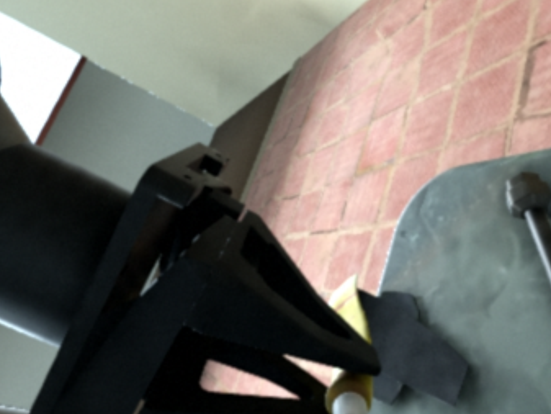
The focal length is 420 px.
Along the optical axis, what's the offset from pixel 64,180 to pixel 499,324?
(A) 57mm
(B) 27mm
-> A
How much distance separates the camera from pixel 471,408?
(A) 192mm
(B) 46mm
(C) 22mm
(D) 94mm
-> A
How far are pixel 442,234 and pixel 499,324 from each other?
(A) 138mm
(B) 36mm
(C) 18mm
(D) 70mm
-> D
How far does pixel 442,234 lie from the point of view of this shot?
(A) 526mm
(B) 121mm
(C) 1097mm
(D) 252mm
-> D
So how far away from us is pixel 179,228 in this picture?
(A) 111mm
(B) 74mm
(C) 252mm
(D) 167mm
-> D
